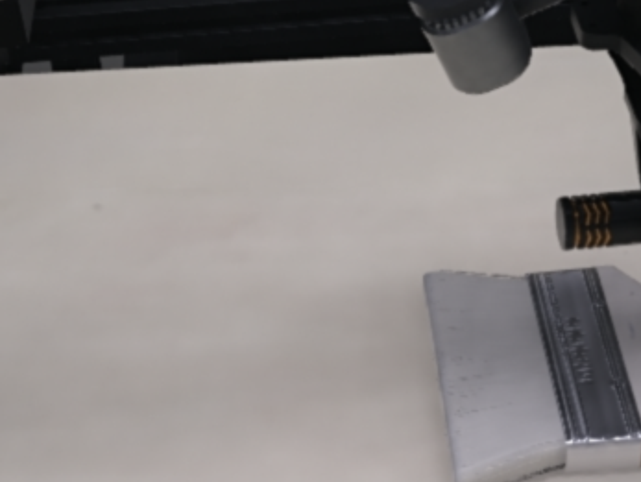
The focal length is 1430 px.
The black screwdriver located at (623, 215) — depth? Report lengths in meters. No need to be exact. Return JSON.
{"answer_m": 0.49}
Need the farther of pixel (338, 24) and the paintbrush located at (510, 353) from the camera. Return JSON.
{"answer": "pixel (338, 24)"}
Is pixel (630, 285) out past 0.9 metres from the camera? Return JSON.
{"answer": false}
Determine the distance from the black screwdriver located at (623, 215) to the paintbrush located at (510, 353). Report lengths in meters. No need to be exact. Return JSON.
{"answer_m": 0.08}
What distance separates pixel (457, 423) from the camera? Report lengths in meters. No need to be exact. Return JSON.
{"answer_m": 0.52}
